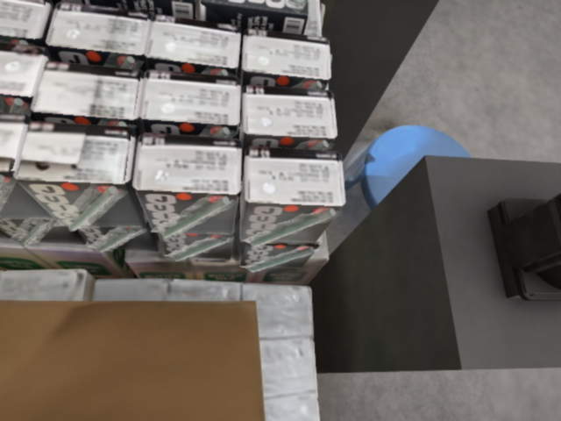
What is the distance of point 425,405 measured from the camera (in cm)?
116.0

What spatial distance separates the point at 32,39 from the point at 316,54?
0.486 ft

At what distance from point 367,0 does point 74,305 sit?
0.516m

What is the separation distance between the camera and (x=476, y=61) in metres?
1.624

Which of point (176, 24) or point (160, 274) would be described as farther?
point (160, 274)

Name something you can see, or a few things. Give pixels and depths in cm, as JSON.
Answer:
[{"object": "standing juice carton", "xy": [101, 181], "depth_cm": 18.6}]

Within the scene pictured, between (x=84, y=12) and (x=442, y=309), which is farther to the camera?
(x=442, y=309)

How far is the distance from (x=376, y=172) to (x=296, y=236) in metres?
0.835

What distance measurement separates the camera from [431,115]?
1.503m

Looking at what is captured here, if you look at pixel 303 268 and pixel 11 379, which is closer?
pixel 11 379

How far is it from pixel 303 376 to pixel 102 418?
14.9cm

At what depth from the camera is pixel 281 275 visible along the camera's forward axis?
36.3 cm

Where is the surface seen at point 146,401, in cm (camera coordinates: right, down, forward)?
(-6.0, 8.6, 18.5)

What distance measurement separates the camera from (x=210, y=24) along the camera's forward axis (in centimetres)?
22.9

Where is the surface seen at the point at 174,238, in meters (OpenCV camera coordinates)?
(-0.067, 0.017, 0.260)

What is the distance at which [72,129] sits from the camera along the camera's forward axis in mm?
193

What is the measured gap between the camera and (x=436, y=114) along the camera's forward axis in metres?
1.508

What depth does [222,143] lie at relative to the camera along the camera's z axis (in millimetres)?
202
